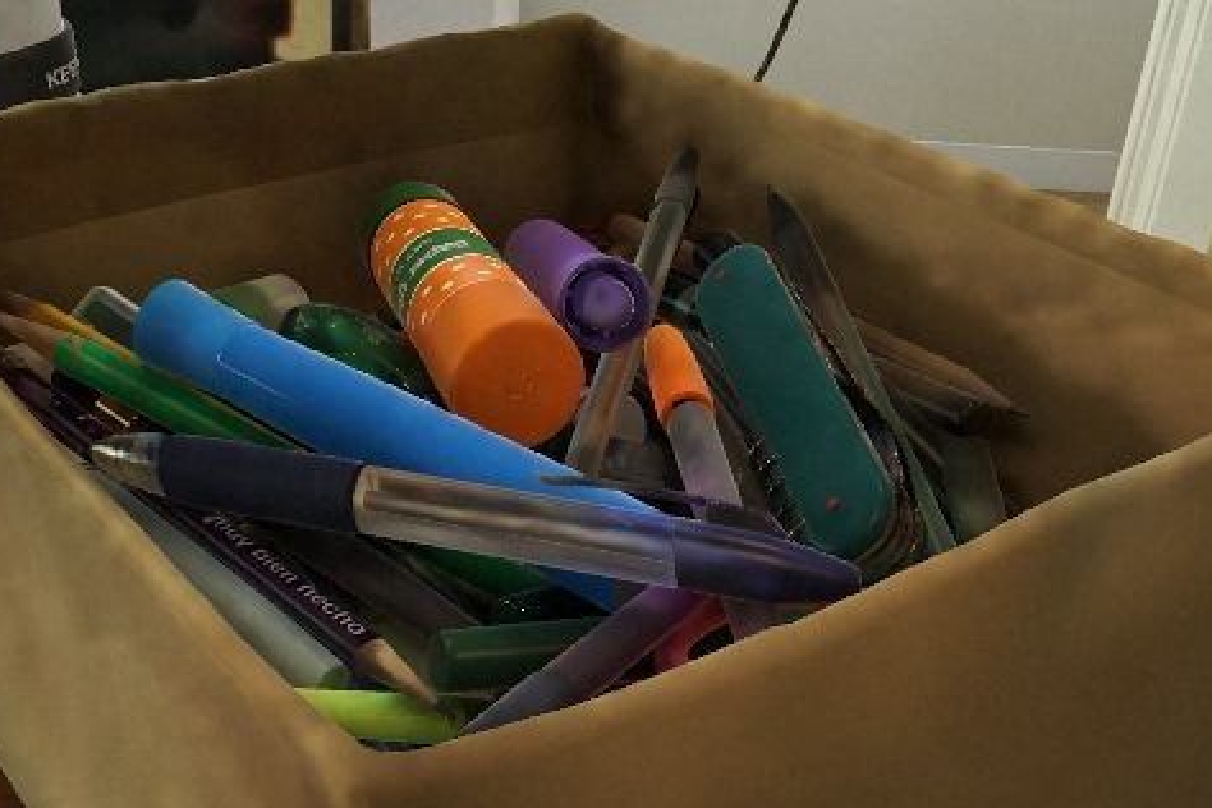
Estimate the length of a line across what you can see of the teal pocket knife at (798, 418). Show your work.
Real size: about 2.3 cm
Edge pixels: (757, 440), (864, 386)
Size in pixels = sqrt((864 - 757)^2 + (440 - 386)^2) = 120 px
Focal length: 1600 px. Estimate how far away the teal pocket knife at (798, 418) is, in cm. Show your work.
Distance from the camera = focal length * real size / size in pixels = 1600 * 2.3 / 120 = 30.7 cm
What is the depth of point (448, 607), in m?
0.278
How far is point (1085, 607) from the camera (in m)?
0.228
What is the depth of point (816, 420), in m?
0.299
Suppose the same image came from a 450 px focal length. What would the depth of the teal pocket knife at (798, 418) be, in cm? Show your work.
Distance from the camera = focal length * real size / size in pixels = 450 * 2.3 / 120 = 8.6 cm
